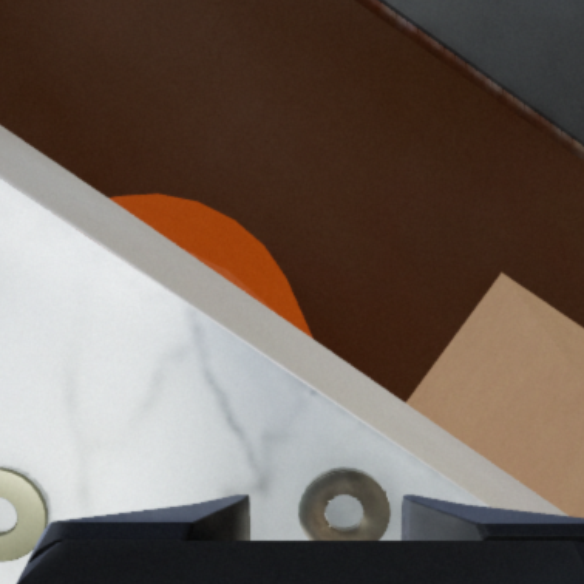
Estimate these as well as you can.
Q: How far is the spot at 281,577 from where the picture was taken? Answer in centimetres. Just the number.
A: 12.9
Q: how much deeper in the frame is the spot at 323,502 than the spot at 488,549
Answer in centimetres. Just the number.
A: 8.7
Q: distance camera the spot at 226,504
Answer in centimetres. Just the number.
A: 17.9
